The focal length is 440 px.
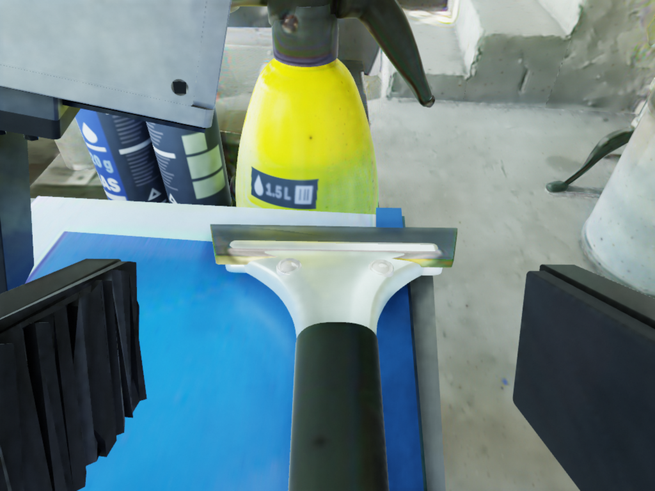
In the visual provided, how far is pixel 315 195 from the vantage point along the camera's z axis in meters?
0.36

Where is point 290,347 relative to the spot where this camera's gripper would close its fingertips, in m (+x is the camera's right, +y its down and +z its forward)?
(-0.015, 0.023, 0.088)

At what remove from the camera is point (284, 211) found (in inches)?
9.13

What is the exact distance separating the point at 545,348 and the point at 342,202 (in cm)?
30.6

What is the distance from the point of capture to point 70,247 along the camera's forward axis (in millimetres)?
210

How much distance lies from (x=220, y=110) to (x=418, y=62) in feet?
0.80

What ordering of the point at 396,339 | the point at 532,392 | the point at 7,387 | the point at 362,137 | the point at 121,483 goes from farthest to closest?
the point at 362,137
the point at 396,339
the point at 121,483
the point at 532,392
the point at 7,387

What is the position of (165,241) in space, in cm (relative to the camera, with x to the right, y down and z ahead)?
(-8.0, -0.2, 21.4)

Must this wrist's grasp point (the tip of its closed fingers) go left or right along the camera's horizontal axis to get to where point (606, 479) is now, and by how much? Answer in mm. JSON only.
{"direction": "right", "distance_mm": 36}

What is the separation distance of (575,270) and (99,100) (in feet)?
0.40

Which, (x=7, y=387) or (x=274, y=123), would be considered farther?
(x=274, y=123)

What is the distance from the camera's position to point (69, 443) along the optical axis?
2.37 inches

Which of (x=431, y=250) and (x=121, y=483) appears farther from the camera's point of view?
(x=431, y=250)

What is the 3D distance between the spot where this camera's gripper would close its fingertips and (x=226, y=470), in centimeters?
8.4

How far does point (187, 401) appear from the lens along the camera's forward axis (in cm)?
15.4

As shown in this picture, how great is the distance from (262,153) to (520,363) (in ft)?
1.00

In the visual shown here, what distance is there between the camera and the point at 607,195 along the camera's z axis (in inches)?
47.79

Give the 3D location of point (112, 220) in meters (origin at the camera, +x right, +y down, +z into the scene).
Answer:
(-0.112, -0.013, 0.225)

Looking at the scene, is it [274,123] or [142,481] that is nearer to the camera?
[142,481]

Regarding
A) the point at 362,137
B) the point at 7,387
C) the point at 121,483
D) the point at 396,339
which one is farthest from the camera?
the point at 362,137

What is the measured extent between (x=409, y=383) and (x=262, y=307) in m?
0.07

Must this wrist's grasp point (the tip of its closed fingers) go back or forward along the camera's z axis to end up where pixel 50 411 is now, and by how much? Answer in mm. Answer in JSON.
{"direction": "back", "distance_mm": 28}

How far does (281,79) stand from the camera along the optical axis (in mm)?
333

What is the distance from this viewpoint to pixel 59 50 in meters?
0.11

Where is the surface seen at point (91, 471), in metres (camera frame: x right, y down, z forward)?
(-0.074, 0.071, 0.137)

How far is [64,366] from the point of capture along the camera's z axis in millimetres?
59

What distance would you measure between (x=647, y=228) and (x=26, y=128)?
130.9cm
